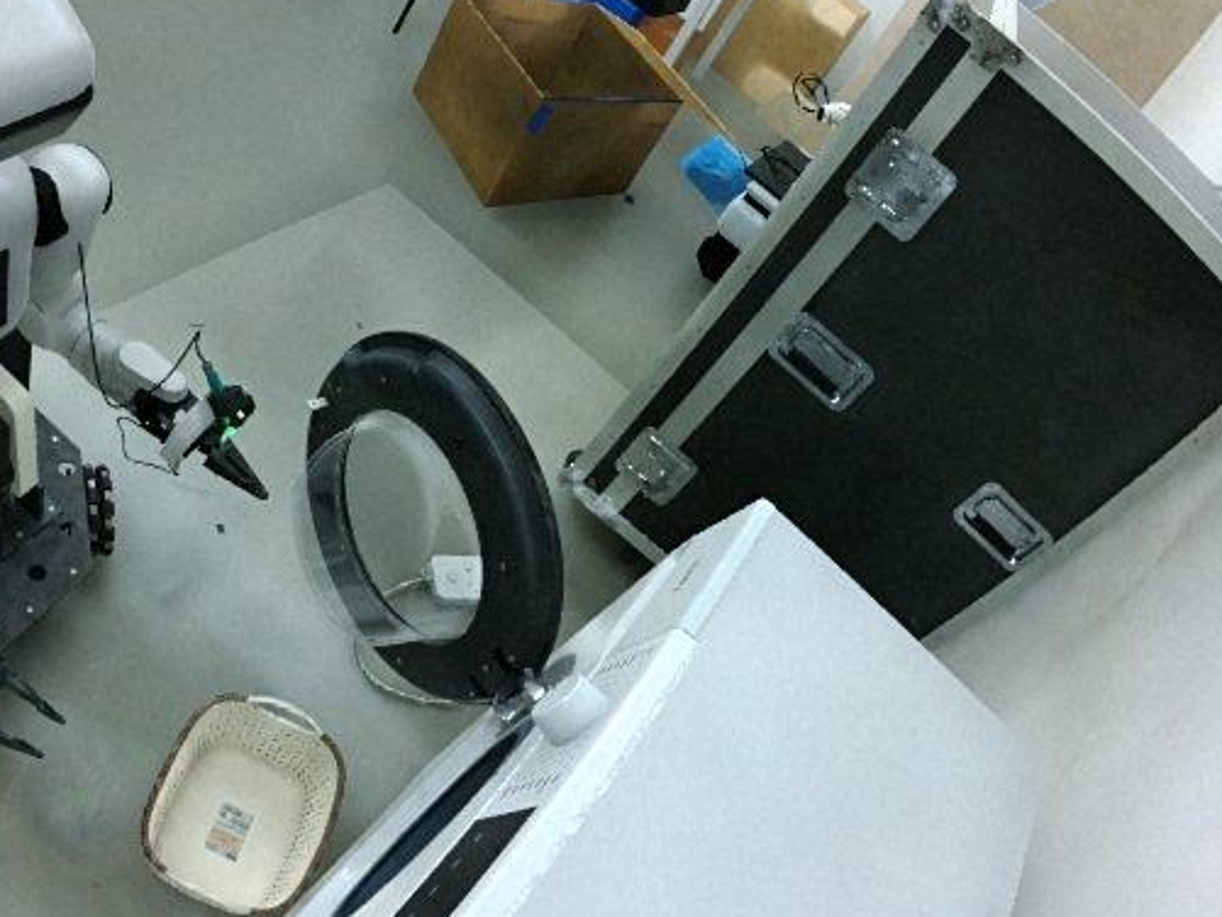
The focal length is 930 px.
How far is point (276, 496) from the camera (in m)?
1.648
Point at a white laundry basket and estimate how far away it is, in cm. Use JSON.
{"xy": [203, 842], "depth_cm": 119.8}
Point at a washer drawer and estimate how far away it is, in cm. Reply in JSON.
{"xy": [693, 586], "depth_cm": 75.9}
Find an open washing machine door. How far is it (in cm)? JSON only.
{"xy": [430, 588], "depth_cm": 99.6}
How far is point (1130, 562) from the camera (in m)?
1.058
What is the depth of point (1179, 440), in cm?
107.0
